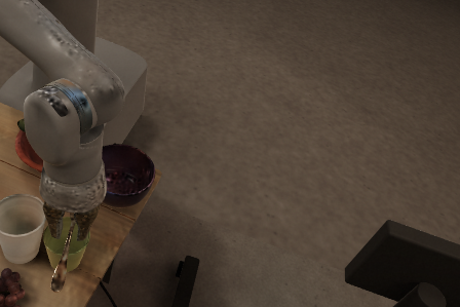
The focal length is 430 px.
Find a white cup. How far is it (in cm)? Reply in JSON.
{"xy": [17, 237], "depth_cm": 68.9}
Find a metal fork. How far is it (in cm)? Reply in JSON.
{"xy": [60, 273], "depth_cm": 68.9}
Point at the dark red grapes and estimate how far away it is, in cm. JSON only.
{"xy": [9, 278], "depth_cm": 71.1}
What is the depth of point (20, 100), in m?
1.30
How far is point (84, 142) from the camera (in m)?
0.55
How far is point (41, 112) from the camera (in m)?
0.49
